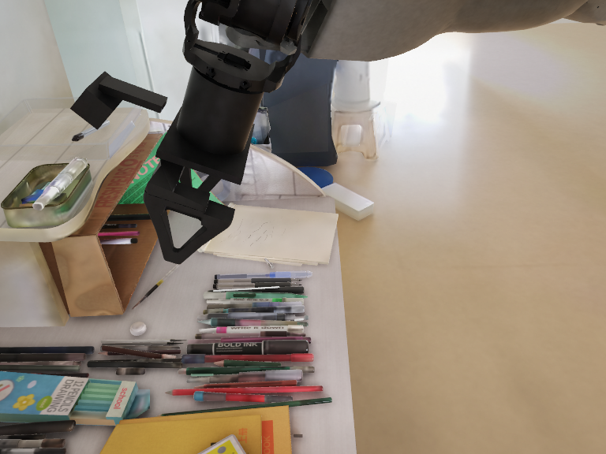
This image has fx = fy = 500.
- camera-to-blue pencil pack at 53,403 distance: 53 centimetres
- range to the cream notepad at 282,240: 78 centimetres
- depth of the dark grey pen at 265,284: 69 centimetres
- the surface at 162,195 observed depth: 37 centimetres
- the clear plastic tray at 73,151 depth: 65 centimetres
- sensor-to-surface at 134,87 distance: 39 centimetres
